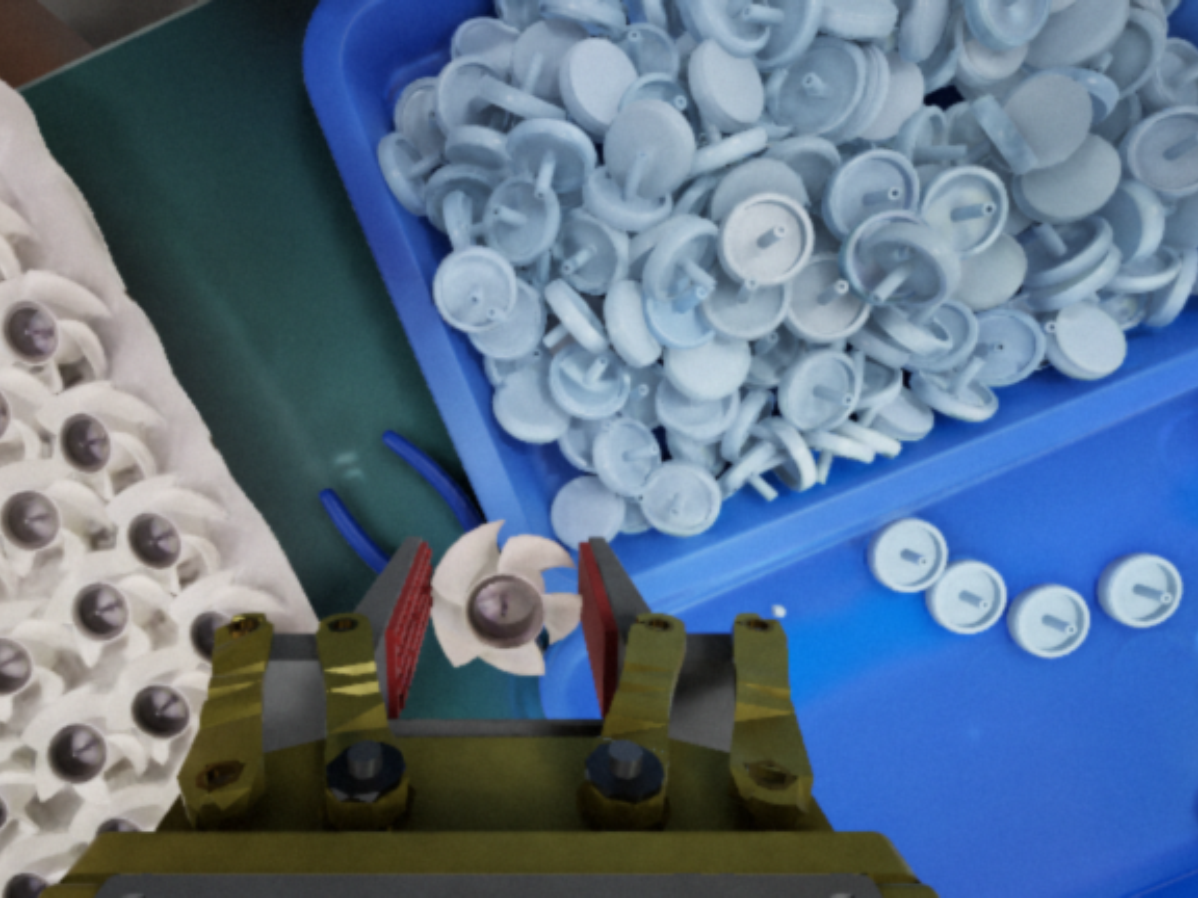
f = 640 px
Query: Could you tell me the width of the round cap at [907, 564]? Say it as you would aloud.
Result: Thirty-three millimetres.
Query: Checking: how far is the rotor at [483, 597] from my camera right now? Say it as you would aloud.
Result: One hundred ninety-three millimetres.
